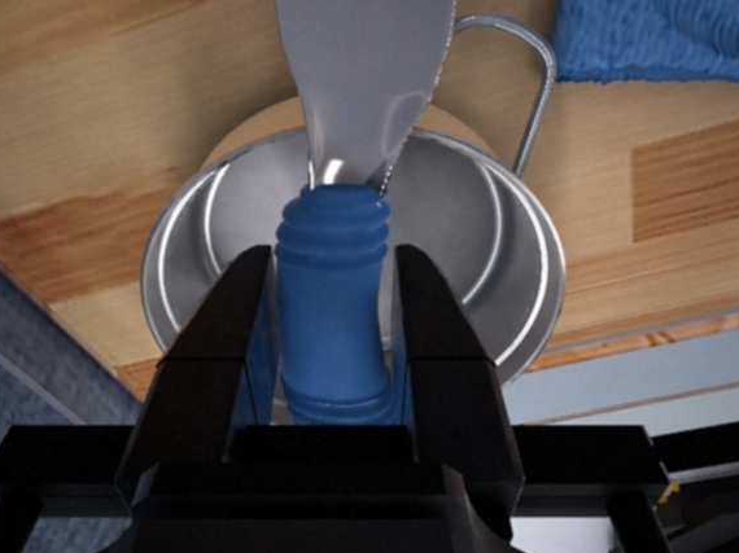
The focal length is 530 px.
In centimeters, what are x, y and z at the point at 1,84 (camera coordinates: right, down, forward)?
(-8.5, -4.4, 12.1)

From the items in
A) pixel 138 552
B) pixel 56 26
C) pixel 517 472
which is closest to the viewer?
pixel 138 552

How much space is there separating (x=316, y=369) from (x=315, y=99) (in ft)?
0.176

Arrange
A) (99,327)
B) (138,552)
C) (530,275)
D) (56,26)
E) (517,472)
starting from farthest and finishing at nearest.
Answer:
(99,327), (530,275), (56,26), (517,472), (138,552)

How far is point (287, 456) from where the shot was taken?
80 mm

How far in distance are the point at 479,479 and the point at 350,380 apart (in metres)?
0.045

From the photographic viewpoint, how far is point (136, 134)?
130 millimetres

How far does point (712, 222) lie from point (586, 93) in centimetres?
6.0

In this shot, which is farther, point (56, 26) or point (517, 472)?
point (56, 26)

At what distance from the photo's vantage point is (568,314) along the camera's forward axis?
0.176 meters

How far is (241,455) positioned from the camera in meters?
0.080

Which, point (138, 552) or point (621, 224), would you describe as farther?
point (621, 224)

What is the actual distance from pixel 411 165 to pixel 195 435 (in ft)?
0.292

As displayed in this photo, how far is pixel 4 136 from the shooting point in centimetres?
12.9

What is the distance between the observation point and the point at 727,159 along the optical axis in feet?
0.463

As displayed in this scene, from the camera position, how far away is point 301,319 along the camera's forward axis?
102mm

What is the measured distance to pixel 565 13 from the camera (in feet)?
0.361

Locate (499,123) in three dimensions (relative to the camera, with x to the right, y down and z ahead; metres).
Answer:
(0.032, -0.038, 0.132)

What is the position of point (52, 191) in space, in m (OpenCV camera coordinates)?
(-0.084, -0.023, 0.139)

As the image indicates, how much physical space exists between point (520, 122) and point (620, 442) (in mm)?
80

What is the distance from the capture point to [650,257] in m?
0.161

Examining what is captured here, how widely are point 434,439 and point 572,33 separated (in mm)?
89

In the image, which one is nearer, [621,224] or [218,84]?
[218,84]
